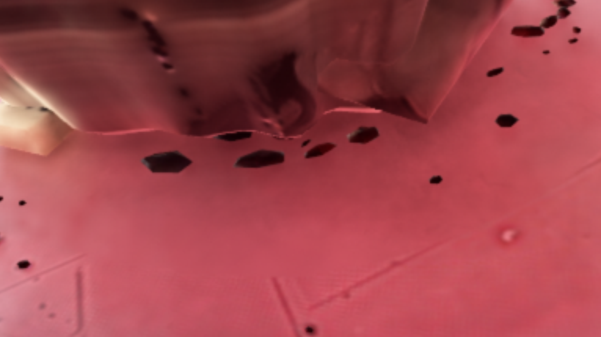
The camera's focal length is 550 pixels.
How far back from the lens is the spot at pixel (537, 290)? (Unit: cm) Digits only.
10.6
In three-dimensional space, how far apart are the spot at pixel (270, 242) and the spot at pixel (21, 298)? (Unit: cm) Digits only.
6.4
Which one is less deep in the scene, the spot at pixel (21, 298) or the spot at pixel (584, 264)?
spot at pixel (584, 264)
